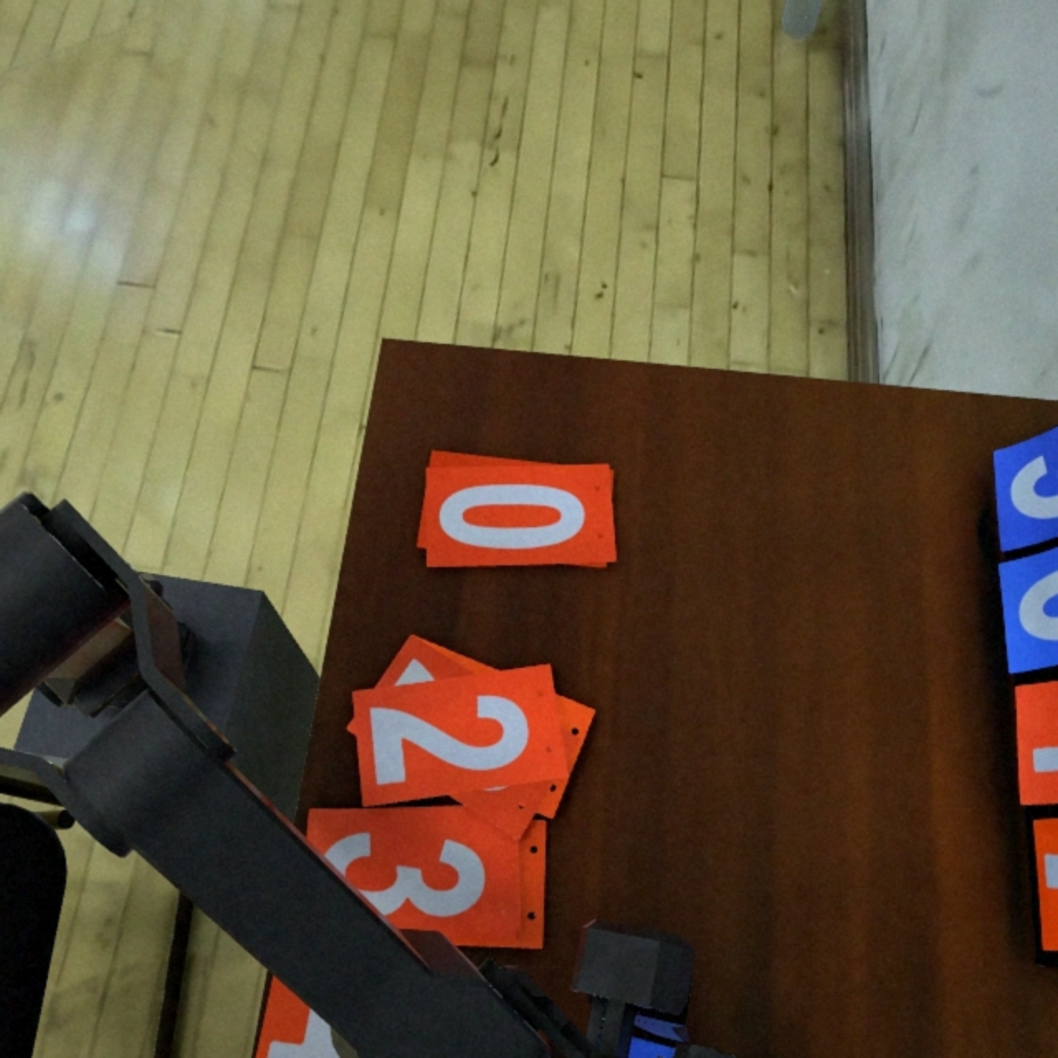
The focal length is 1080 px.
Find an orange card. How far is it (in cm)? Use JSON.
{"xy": [430, 734], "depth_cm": 73.5}
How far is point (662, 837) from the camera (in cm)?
71.8
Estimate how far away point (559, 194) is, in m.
1.866
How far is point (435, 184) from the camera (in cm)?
187.5
